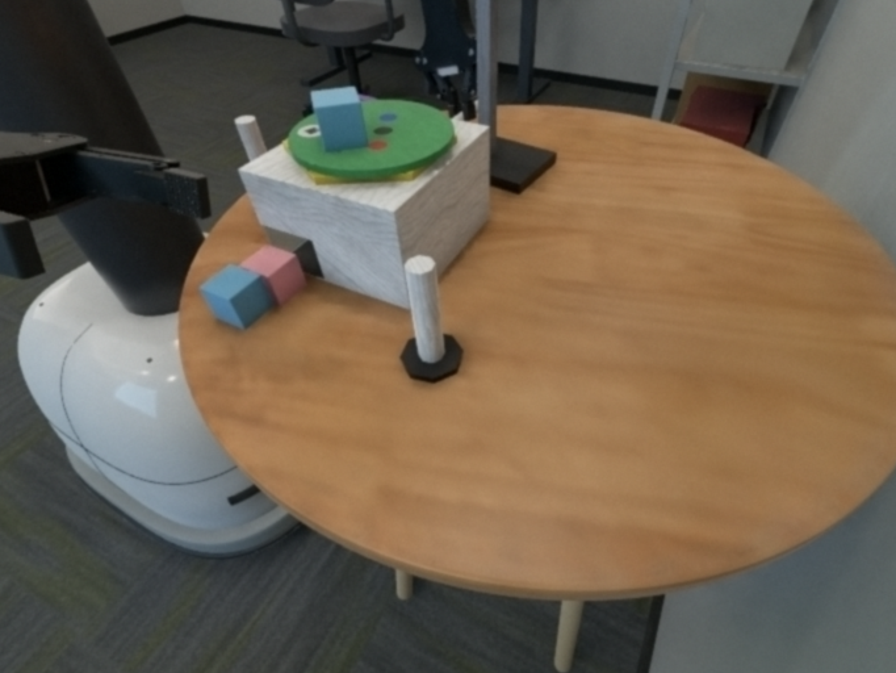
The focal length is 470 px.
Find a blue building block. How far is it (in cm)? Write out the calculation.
Pixel: (235, 300)
Opposite edges: (220, 272), (256, 320)
Span in the image = sqrt((256 - 220)^2 + (320 - 272)^2) = 60 px
Actual span: about 4.2 cm
Depth = focal length * actual span / span in the image = 470 * 4.2 / 60 = 32.9 cm
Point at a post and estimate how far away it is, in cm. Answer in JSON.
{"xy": [432, 352], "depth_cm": 30.2}
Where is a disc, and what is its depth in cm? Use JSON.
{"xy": [414, 146], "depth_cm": 32.4}
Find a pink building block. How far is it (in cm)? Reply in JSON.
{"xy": [288, 268], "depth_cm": 34.8}
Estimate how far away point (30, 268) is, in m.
0.149
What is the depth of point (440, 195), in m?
0.338
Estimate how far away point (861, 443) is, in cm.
27.3
